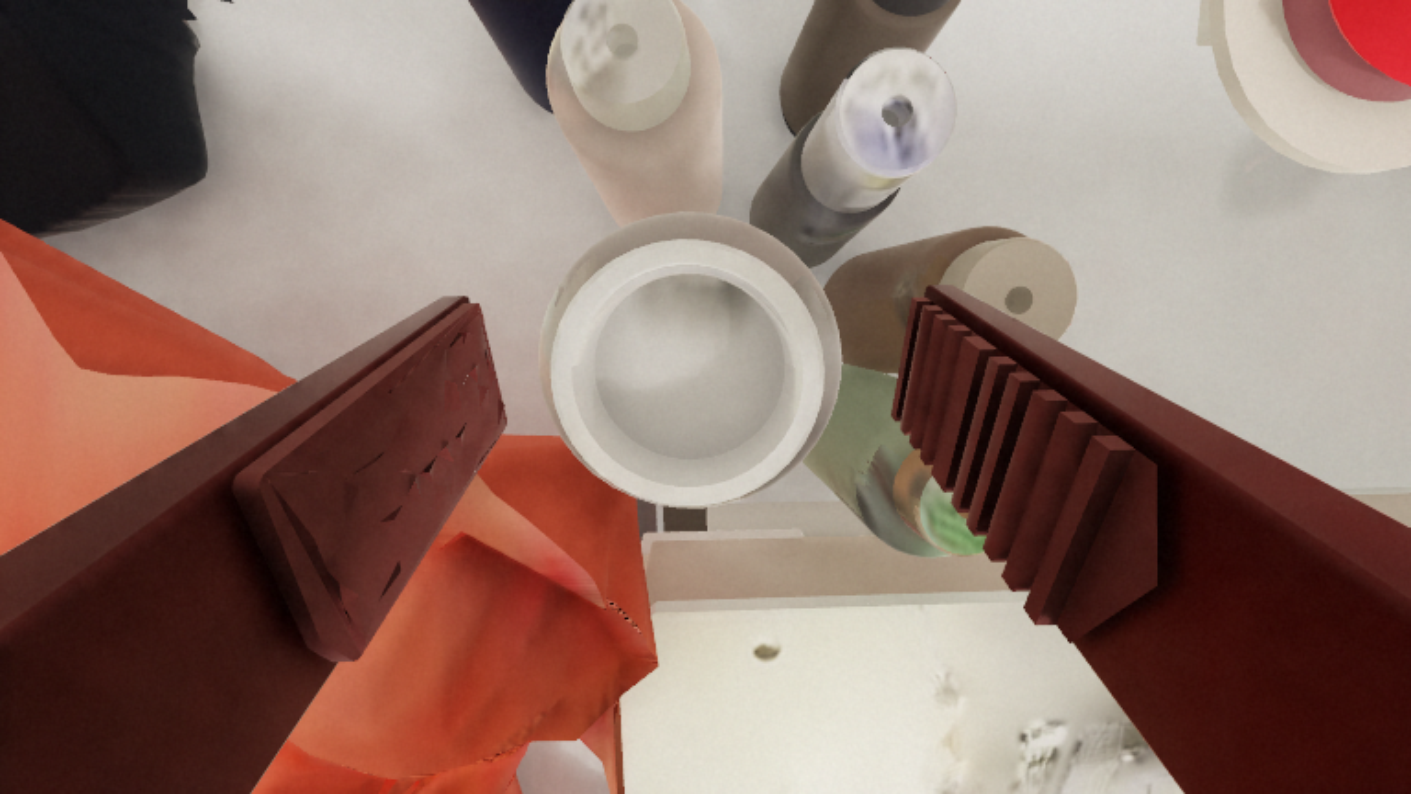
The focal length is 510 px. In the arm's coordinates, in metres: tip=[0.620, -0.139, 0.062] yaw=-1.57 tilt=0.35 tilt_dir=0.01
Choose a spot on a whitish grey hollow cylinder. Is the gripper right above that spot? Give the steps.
Whitish grey hollow cylinder: at (688, 357)
Spot straight below the gripper: (700, 355)
Offset right in the picture ≈ -0.002 m
Offset up in the picture ≈ 0.000 m
Picture right, in the arm's axes = (cos(yaw), sin(yaw)) = (cos(-1.57), sin(-1.57)) = (0.001, -1.000)
Picture up, in the arm's axes = (-sin(yaw), cos(yaw)) = (1.000, 0.001)
Move = offset right * picture right + offset up * picture up = -0.002 * (0.001, -1.000) + 0.000 * (1.000, 0.001) = (0.000, 0.002) m
Goal = tip + move = (0.620, -0.139) + (0.000, 0.002) = (0.620, -0.137) m
Length of the move = sqrt(0.000^2 + 0.002^2) = 0.002 m
Lined up (within 0.02 m)? 0.002 < 0.02, so yes
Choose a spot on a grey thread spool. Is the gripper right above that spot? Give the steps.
Grey thread spool: at (888, 146)
Spot straight below the gripper: (700, 355)
Offset right in the picture ≈ 0.045 m
Offset up in the picture ≈ 0.046 m
Picture right, in the arm's axes = (cos(yaw), sin(yaw)) = (cos(-1.57), sin(-1.57)) = (0.001, -1.000)
Picture up, in the arm's axes = (-sin(yaw), cos(yaw)) = (1.000, 0.001)
Move = offset right * picture right + offset up * picture up = 0.045 * (0.001, -1.000) + 0.046 * (1.000, 0.001) = (0.046, -0.045) m
Goal = tip + move = (0.620, -0.139) + (0.046, -0.045) = (0.666, -0.184) m
Length of the move = sqrt(0.046^2 + (-0.045)^2) = 0.064 m
Lined up (within 0.02 m)? 0.064 >= 0.02, so no
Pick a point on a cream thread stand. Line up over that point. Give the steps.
Cream thread stand: at (1290, 92)
Spot straight below the gripper: (700, 355)
Offset right in the picture ≈ 0.122 m
Offset up in the picture ≈ 0.050 m
Picture right, in the arm's axes = (cos(yaw), sin(yaw)) = (cos(-1.57), sin(-1.57)) = (0.001, -1.000)
Picture up, in the arm's axes = (-sin(yaw), cos(yaw)) = (1.000, 0.001)
Move = offset right * picture right + offset up * picture up = 0.122 * (0.001, -1.000) + 0.050 * (1.000, 0.001) = (0.050, -0.122) m
Goal = tip + move = (0.620, -0.139) + (0.050, -0.122) = (0.670, -0.261) m
Length of the move = sqrt(0.050^2 + (-0.122)^2) = 0.132 m
Lined up already (within 0.02 m)? 0.132 >= 0.02, so no
